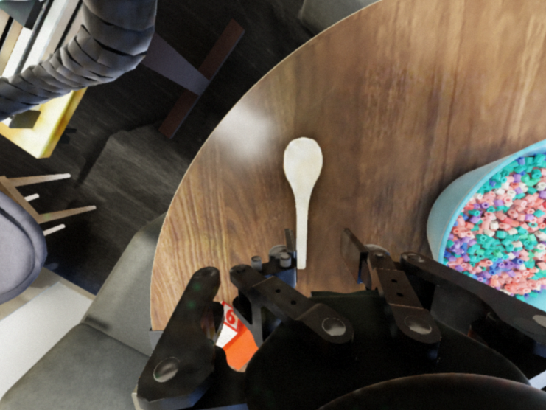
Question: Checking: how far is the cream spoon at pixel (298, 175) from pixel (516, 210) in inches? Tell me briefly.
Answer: It's about 7.5 in.

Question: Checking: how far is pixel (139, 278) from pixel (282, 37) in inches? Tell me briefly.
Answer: It's about 47.3 in.

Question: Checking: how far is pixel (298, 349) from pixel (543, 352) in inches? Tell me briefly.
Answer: It's about 3.0 in.

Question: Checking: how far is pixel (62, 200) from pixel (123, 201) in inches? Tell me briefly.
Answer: It's about 13.3 in.

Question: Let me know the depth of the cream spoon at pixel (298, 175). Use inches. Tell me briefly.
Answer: Its depth is about 8.7 in.

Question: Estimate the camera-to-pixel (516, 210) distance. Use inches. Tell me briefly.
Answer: I'd say 7.6 in.

